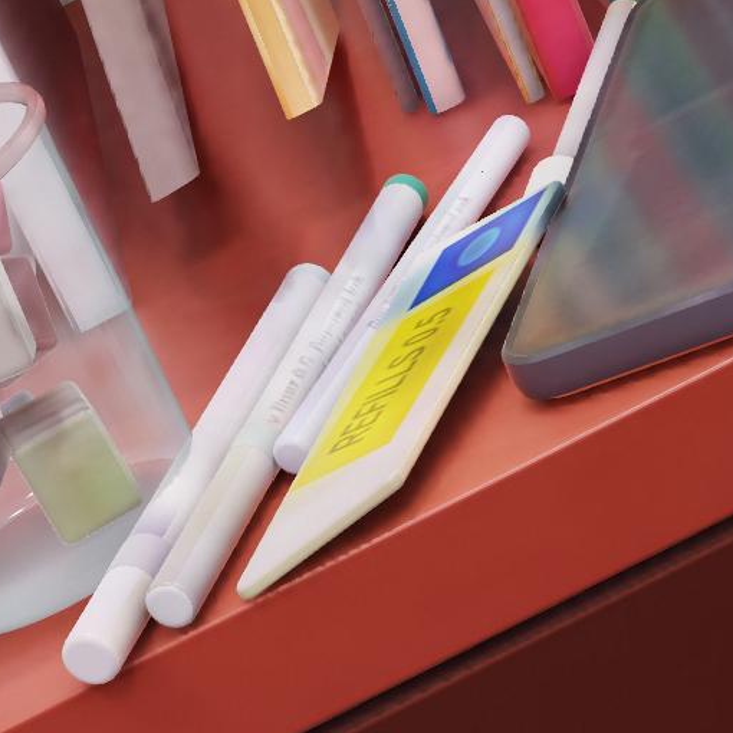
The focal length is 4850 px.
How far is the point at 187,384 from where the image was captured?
895 mm

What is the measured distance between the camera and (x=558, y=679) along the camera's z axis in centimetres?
79.7

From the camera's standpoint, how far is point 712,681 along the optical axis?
0.799m

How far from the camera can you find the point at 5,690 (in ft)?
2.651

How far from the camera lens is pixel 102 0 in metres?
0.908

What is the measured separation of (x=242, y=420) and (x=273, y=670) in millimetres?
64

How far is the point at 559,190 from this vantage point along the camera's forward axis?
2.797ft

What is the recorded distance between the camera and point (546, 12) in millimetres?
925

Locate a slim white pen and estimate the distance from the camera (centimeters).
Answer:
[168, 608], 79.1 centimeters

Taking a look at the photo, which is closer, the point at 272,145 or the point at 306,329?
the point at 306,329

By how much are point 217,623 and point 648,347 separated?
0.274 feet

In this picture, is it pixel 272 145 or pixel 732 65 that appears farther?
pixel 272 145

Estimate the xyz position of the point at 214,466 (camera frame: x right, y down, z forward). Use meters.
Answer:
(-0.026, 0.017, 0.831)

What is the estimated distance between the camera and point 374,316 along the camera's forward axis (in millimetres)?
855

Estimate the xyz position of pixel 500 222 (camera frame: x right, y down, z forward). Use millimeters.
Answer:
(24, -25, 855)

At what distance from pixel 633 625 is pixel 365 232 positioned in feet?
0.413

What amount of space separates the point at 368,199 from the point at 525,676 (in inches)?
6.54

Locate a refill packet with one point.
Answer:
(485, 256)
